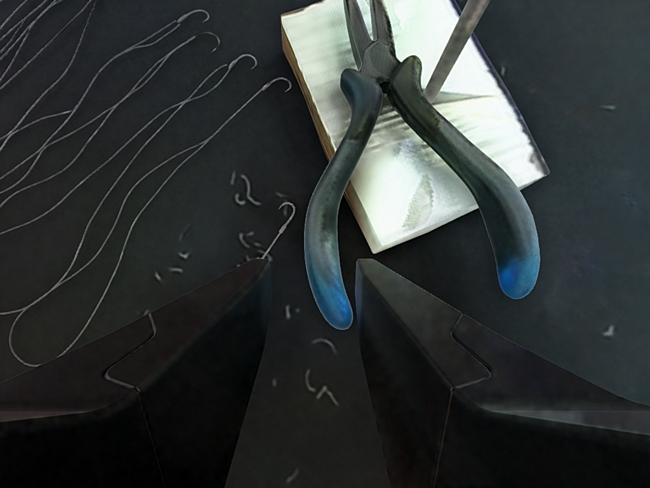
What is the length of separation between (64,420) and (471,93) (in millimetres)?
144

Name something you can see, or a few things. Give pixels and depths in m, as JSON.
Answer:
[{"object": "thin grey string", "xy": [187, 100], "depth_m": 0.145}, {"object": "thin rod", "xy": [461, 37], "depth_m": 0.094}, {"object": "pliers", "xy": [376, 59], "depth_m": 0.119}]

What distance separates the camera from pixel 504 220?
0.352 ft

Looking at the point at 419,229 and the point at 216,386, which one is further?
the point at 419,229

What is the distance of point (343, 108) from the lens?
12.5 centimetres

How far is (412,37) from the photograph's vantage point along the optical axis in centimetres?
13.2

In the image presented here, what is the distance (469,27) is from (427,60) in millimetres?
42

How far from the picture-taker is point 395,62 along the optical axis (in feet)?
0.39

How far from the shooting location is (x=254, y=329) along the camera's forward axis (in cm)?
6.8

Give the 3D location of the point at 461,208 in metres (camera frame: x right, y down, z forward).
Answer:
(0.048, -0.013, 0.119)

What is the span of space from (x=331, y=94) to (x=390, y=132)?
0.03m

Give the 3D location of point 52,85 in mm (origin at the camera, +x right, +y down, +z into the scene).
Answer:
(-117, -68, 146)

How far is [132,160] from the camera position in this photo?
141mm

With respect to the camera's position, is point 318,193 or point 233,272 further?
point 318,193

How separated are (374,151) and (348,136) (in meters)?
0.01

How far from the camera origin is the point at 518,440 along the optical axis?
0.078ft

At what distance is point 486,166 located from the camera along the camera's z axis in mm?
110

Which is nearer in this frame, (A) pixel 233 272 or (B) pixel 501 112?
(A) pixel 233 272
